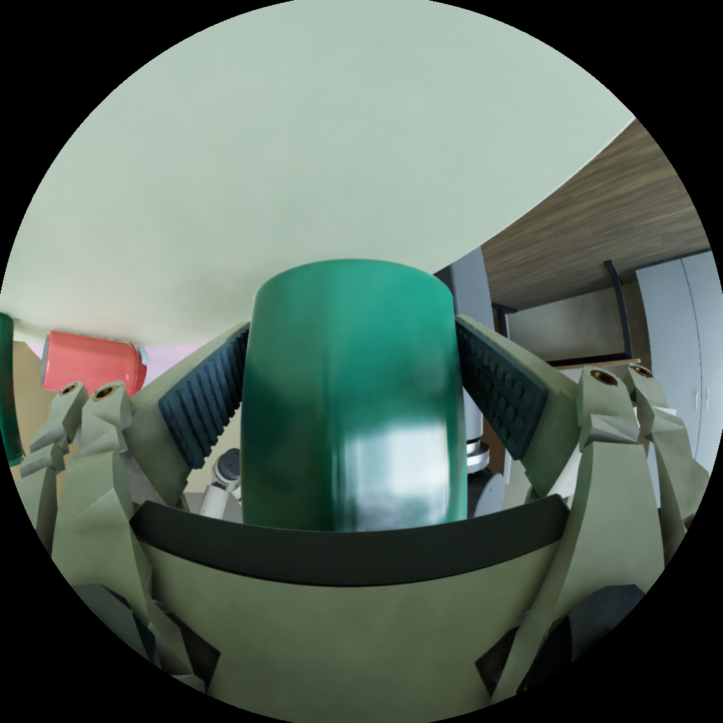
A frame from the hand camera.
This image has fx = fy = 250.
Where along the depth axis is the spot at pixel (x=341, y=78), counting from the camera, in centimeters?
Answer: 2.6 centimeters
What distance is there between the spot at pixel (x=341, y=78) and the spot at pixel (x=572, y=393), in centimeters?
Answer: 7.4 centimeters
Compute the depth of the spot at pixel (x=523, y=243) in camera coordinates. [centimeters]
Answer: 114.5 centimeters
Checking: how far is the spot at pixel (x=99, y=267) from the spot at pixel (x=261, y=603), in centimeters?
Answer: 15.0 centimeters
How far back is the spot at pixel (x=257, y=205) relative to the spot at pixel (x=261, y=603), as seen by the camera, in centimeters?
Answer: 5.4 centimeters
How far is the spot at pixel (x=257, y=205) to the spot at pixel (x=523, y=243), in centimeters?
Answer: 158.1 centimeters
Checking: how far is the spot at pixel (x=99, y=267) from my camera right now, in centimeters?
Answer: 7.0 centimeters
